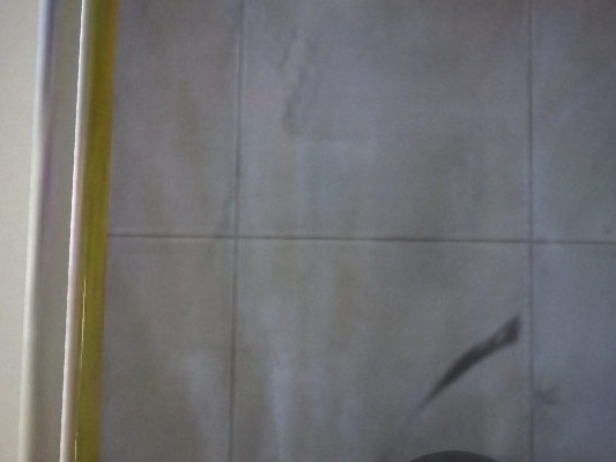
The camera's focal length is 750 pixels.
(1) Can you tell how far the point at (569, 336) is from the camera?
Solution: 0.274 m
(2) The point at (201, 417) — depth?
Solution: 0.279 m
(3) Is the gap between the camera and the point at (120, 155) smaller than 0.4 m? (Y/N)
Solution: Y
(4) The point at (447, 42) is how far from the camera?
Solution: 0.285 m
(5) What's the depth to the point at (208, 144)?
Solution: 0.287 m
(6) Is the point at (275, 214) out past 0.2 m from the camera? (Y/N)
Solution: Y
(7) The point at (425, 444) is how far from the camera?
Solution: 0.274 m
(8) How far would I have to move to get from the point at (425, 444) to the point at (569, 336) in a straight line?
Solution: 0.065 m
